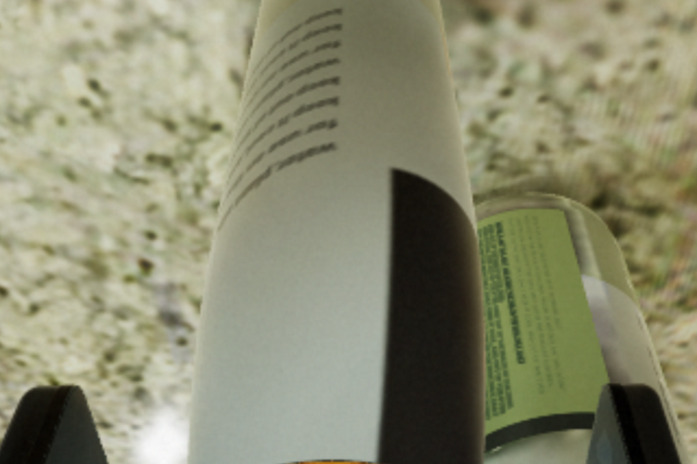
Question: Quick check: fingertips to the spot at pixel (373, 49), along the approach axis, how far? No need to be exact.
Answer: 5 cm

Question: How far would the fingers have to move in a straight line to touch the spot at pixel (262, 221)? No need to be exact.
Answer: 3 cm

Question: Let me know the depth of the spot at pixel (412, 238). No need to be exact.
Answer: 10 cm

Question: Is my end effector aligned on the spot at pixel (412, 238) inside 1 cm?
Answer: no

